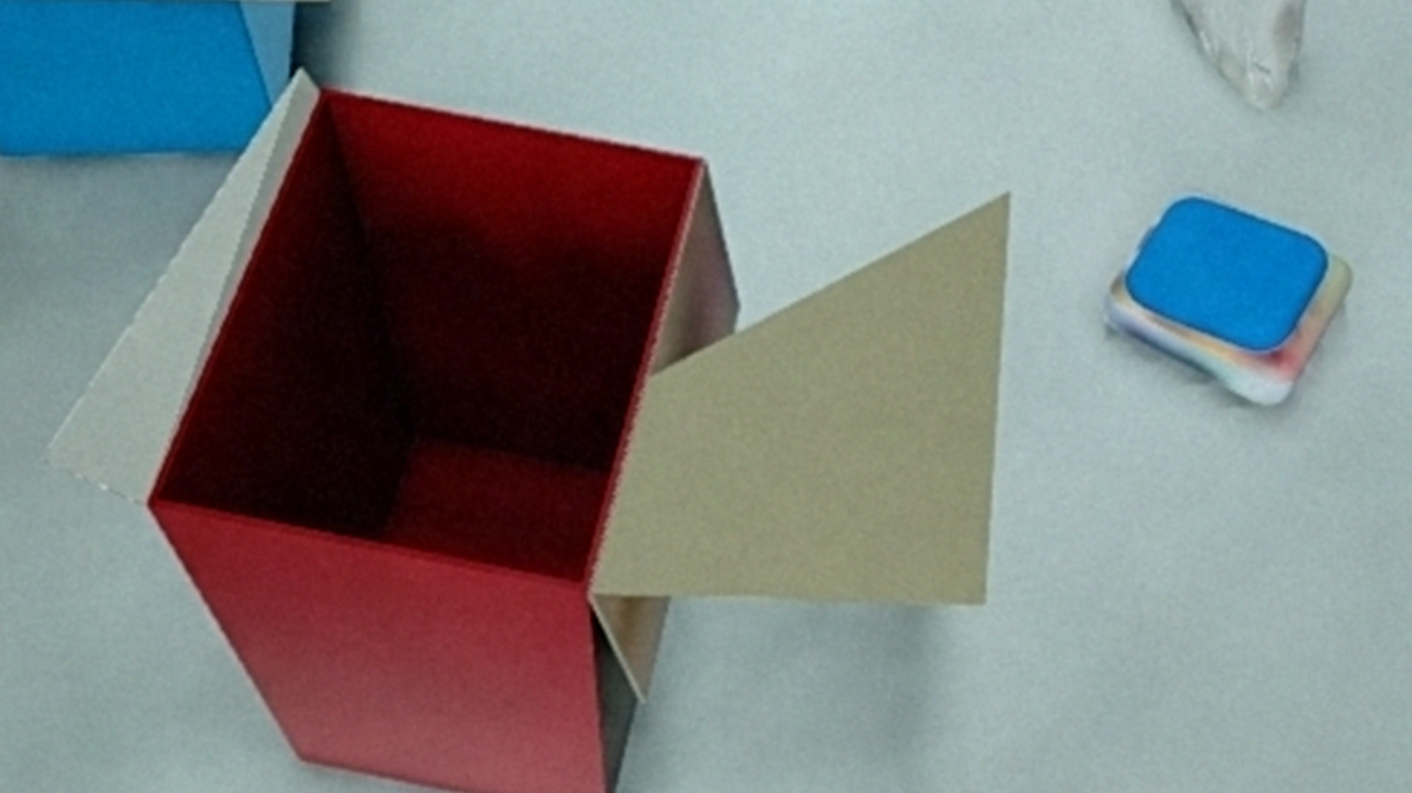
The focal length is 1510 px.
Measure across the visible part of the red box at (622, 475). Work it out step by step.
Real size ≈ 34.9 cm
Edges: (89, 384), (988, 539)
Size in the image = √((988 − 89)² + (539 − 384)²) = 912 px
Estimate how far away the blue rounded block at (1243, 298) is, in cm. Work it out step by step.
Real size ≈ 11.9 cm
Edges: (1137, 243), (1322, 339)
Size in the image = √((1322 − 1137)² + (339 − 243)²) = 208 px
Distance from the camera = focal length × real size ÷ size in the image = 1510 × 11.9 ÷ 208 = 86.4 cm
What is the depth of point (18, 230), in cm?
89.7
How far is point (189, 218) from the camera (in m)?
0.906
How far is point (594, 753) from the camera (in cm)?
66.6
